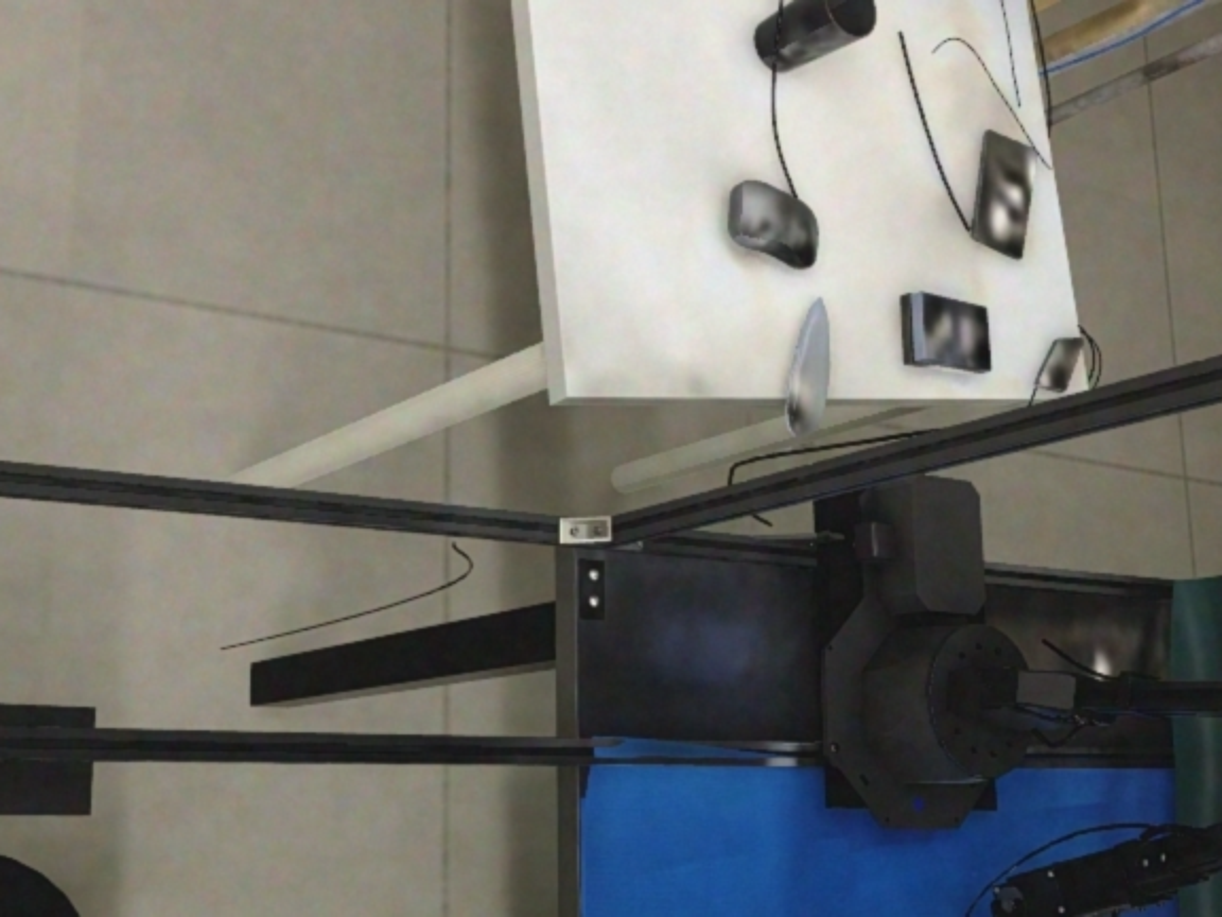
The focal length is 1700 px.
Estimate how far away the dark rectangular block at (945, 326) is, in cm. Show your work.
Actual size ~ 6.9 cm
Edges: (945, 297), (945, 371)
Size in the image = 371 - 297 = 74 px
Depth = focal length * actual size / size in the image = 1700 * 6.9 / 74 = 158.5 cm
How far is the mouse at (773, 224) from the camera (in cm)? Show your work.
Actual size ~ 5.6 cm
Edges: (762, 252), (787, 193)
Size in the image = sqrt((787 - 762)**2 + (252 - 193)**2) = 64 px
Depth = focal length * actual size / size in the image = 1700 * 5.6 / 64 = 148.8 cm
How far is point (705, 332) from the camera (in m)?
1.449
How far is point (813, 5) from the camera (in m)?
1.478
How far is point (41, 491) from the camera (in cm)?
106.9
